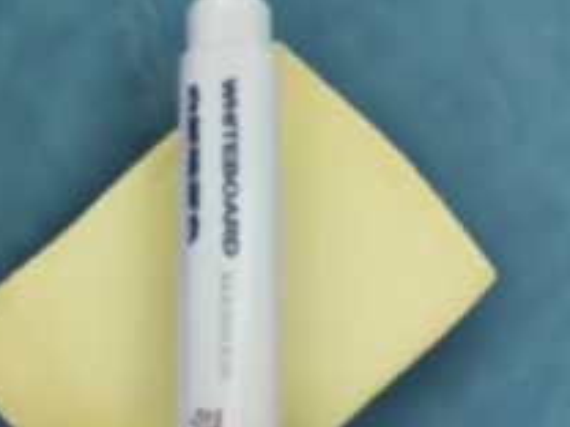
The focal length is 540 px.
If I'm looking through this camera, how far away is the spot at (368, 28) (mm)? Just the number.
126
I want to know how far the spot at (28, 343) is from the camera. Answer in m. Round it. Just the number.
0.09
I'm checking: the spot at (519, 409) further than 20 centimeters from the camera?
no
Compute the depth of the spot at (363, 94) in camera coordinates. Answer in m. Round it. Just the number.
0.12
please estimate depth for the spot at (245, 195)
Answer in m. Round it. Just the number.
0.07
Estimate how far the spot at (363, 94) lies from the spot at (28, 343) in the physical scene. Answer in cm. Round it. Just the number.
9
